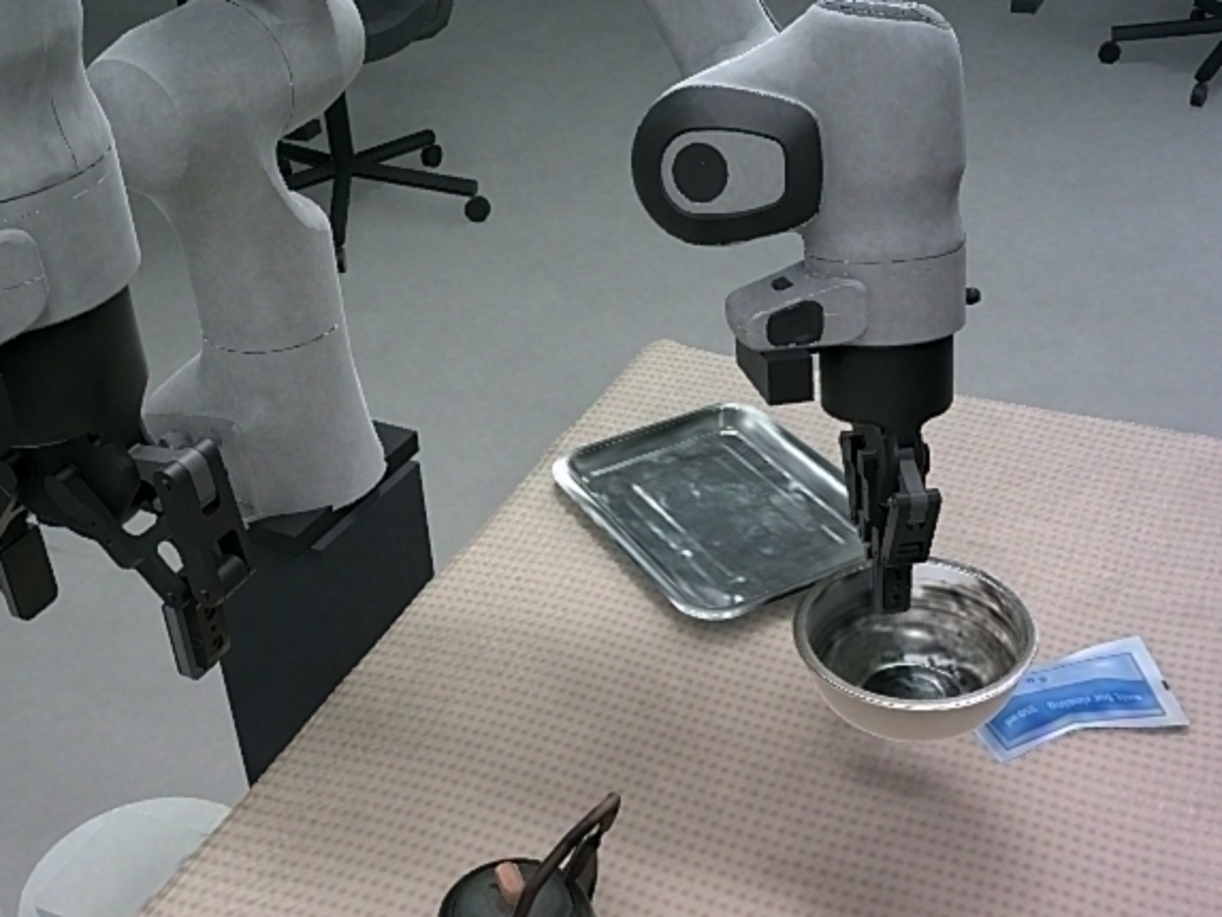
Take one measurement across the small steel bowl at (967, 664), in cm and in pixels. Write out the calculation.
True span: about 13.0 cm
Edges: (798, 649), (1038, 649)
Span in pixels = 1038 - 798 = 240 px
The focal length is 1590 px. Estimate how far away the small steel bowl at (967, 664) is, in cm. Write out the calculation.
Distance from the camera = focal length * true span / span in pixels = 1590 * 13.0 / 240 = 86.1 cm
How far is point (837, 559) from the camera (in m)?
1.176
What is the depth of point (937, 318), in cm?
86.0
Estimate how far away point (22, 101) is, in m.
0.500
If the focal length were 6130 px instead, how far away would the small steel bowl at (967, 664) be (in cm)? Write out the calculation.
Distance from the camera = focal length * true span / span in pixels = 6130 * 13.0 / 240 = 332.0 cm
